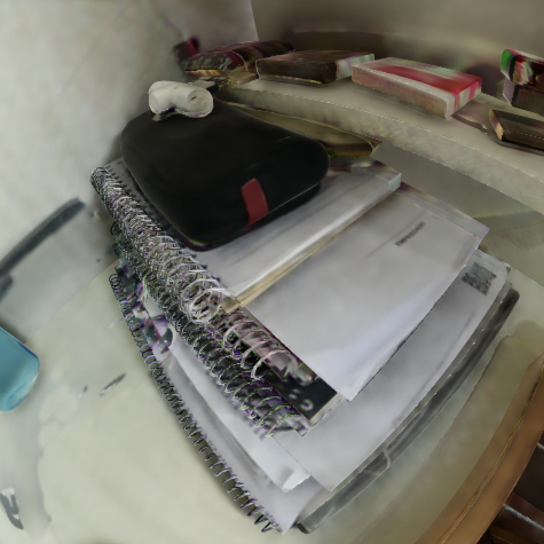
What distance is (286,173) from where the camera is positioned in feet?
0.472

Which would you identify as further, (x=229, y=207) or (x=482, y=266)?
(x=482, y=266)

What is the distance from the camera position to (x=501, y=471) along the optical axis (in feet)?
0.333

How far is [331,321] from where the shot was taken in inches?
5.34

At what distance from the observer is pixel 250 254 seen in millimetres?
151

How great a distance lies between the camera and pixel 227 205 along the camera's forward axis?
0.450 ft

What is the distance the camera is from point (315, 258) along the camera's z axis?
161 mm

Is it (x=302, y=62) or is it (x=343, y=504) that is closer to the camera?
(x=343, y=504)

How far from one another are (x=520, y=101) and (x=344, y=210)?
112mm

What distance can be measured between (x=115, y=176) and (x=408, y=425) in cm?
29.6

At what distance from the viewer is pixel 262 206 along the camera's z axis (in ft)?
0.473

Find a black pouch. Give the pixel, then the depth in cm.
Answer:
(205, 198), 13.7 cm

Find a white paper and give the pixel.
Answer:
[407, 245]

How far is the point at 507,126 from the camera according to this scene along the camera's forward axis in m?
0.102

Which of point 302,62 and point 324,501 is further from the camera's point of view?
point 302,62

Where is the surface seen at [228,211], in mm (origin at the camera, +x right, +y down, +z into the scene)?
(-20, -28, 138)

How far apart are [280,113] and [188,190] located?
11.1 cm

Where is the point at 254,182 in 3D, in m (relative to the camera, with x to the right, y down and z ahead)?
(-0.009, -0.042, 0.140)

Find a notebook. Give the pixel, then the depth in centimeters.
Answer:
(330,213), 16.1 centimeters

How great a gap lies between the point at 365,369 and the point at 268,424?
6.8cm
